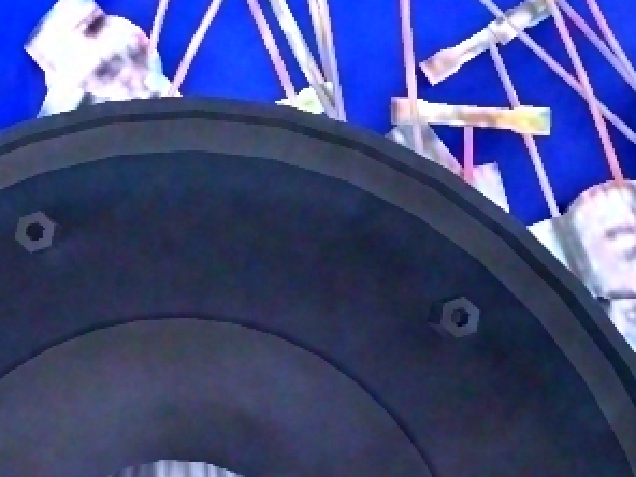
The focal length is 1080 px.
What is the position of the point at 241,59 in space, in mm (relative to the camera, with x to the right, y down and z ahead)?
(-17, -40, 240)

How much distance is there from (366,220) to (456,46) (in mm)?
133

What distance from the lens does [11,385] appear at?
0.116 meters

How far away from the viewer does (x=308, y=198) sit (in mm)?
111

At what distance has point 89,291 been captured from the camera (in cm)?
11.5

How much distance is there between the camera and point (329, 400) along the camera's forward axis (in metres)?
0.120

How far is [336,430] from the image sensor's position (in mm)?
120

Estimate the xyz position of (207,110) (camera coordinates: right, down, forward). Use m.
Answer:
(-0.011, -0.012, 0.102)

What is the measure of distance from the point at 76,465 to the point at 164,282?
0.071ft

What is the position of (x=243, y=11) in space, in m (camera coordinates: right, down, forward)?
(-0.017, -0.051, 0.241)

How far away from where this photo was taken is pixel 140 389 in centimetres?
11.8

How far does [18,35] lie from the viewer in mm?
225

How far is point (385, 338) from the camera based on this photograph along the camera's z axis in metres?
0.118

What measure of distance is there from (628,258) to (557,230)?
1.6 cm

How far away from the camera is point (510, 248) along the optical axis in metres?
0.109
